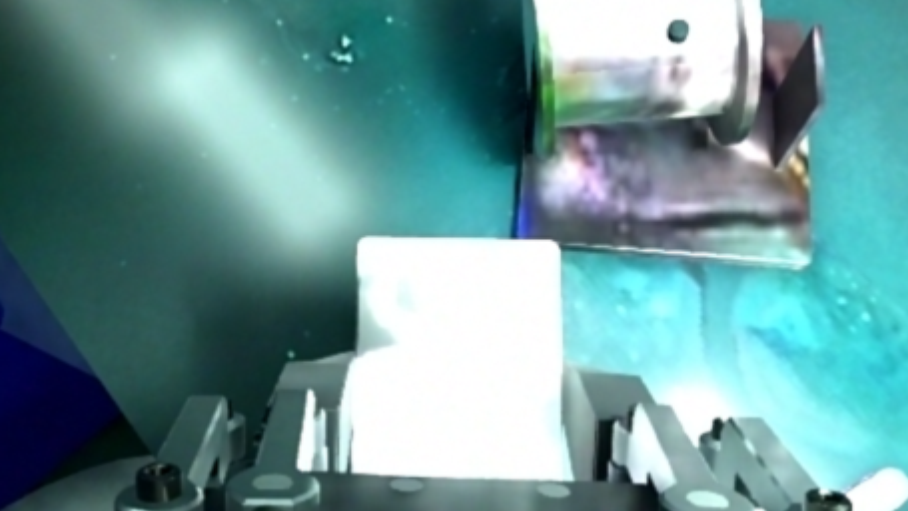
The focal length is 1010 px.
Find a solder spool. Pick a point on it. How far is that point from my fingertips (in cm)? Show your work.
Where the fingertips would meet: pixel (454, 367), depth ≈ 23.3 cm
Solder spool: pixel (653, 98), depth ≈ 26.5 cm
Ahead = object depth − fingertip depth = 26.5 − 23.3 = 3.2 cm
Right of the fingertips ≈ 5.4 cm
Down from the fingertips ≈ -6.4 cm
Straight-line distance = √(ahead² + right² + down²) = √(3.2² + 5.4² + (-6.4)²) = 9.0 cm
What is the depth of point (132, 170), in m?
0.322
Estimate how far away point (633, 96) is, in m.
0.265
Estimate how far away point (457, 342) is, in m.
0.217
